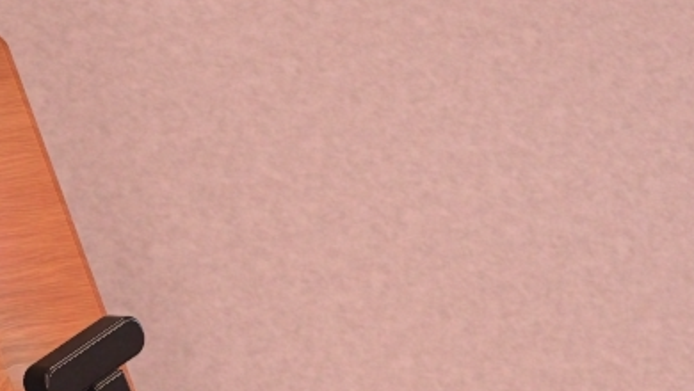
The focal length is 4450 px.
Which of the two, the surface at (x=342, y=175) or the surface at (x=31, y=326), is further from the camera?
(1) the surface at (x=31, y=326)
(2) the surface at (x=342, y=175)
(2)

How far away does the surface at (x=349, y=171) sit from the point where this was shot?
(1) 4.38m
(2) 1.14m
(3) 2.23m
(1)

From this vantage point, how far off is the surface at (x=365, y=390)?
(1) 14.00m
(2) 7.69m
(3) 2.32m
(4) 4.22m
(4)

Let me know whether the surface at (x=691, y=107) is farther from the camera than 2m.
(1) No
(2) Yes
(2)

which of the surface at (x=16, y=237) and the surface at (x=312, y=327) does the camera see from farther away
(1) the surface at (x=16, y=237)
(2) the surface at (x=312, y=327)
(2)

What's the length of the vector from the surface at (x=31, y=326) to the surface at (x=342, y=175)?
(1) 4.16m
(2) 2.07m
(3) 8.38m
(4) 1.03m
(4)

